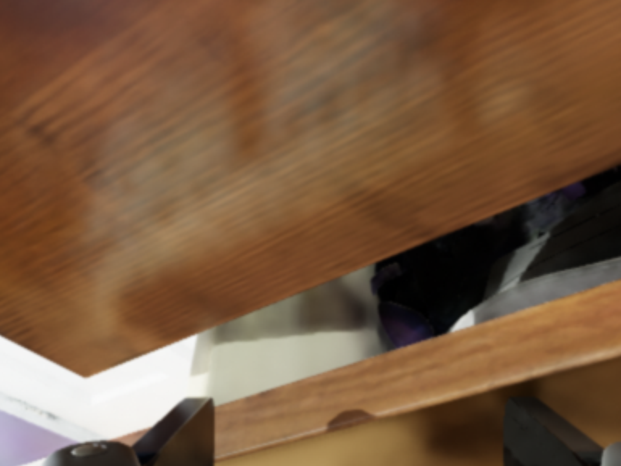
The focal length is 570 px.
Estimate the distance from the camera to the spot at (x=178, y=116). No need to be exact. approximately 12 cm
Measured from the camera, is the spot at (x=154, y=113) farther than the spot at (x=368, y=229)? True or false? false
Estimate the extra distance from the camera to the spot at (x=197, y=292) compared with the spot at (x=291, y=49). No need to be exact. approximately 6 cm
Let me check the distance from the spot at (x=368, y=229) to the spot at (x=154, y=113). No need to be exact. approximately 6 cm
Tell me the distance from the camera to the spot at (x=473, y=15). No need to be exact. approximately 10 cm
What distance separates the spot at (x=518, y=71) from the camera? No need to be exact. approximately 11 cm
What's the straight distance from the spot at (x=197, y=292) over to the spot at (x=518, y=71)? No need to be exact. approximately 10 cm
